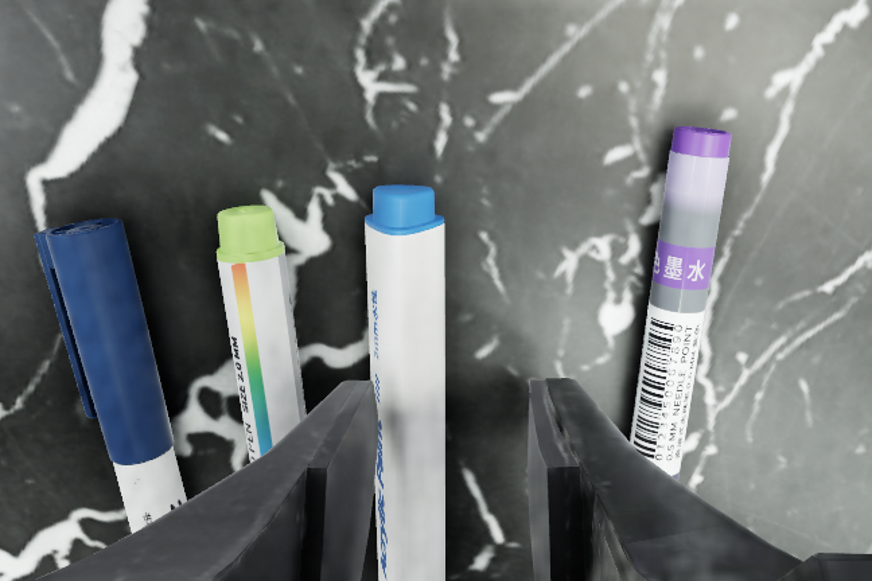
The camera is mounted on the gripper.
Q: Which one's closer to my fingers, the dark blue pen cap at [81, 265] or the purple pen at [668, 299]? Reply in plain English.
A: Closer one's the purple pen.
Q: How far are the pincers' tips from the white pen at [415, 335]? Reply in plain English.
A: 11 mm from the fingertips.
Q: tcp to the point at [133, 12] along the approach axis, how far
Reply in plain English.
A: Approx. 44 mm.
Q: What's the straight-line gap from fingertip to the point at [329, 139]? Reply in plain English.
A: It's 43 mm.
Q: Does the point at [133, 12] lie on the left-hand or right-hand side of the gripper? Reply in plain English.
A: The answer is left.
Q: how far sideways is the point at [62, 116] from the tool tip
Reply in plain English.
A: That's 65 mm to the left.
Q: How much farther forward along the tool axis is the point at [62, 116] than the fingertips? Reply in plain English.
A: 34 mm more.
